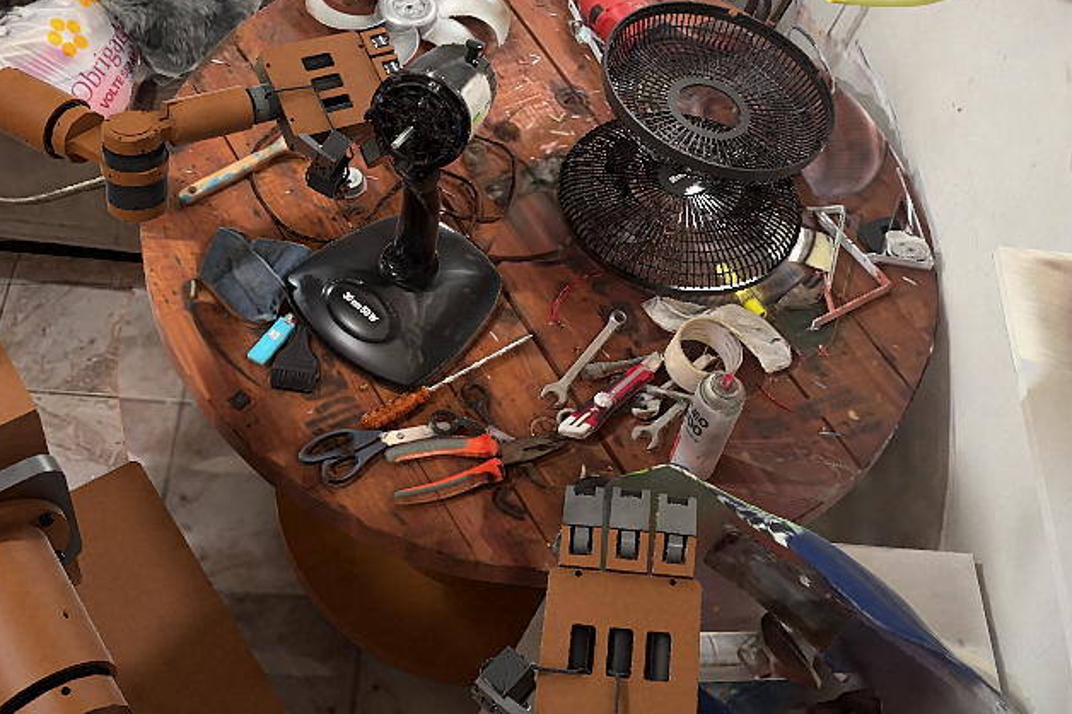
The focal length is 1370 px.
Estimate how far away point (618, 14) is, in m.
1.978
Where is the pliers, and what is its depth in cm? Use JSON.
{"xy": [410, 451], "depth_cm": 153.6}
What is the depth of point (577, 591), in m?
1.038
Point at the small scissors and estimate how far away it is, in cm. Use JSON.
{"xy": [478, 410], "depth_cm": 159.2}
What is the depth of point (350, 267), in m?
1.653
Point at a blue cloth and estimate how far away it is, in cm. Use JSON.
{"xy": [234, 274], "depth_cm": 161.9}
